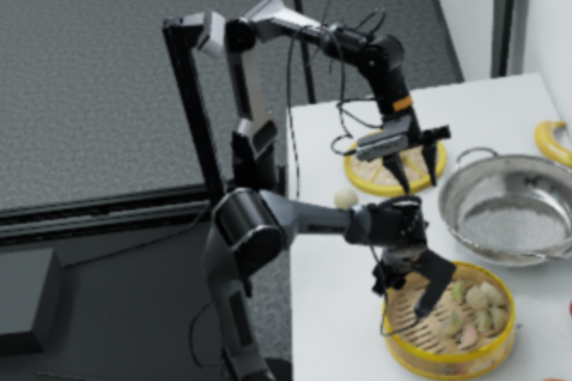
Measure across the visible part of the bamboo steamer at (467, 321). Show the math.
Physical size ≈ 21.9 cm
Edges: (420, 375), (503, 282)
Size in the image = sqrt((503 - 420)^2 + (375 - 282)^2) = 125 px
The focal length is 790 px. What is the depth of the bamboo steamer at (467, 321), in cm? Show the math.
Depth = focal length * physical size / size in the image = 790 * 21.9 / 125 = 138.4 cm
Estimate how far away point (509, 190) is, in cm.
159.0
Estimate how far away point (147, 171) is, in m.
3.15
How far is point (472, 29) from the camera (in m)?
2.75
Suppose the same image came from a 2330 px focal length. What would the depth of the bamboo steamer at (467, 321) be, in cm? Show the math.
Depth = focal length * physical size / size in the image = 2330 * 21.9 / 125 = 408.2 cm
